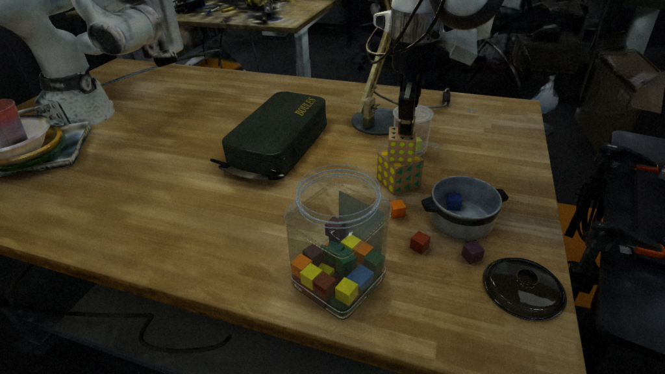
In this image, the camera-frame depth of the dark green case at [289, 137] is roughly 899 millimeters.
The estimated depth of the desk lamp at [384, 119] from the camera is 1077 millimeters.
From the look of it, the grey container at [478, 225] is 692 millimeters from the camera.
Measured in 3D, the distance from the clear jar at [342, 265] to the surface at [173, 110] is 894 millimeters.
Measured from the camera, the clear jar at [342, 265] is 526 millimeters away.
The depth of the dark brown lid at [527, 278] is 612 millimeters.
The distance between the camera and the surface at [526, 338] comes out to 568 millimeters.
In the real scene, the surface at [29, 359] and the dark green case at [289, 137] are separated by 1269 millimeters, point to point.
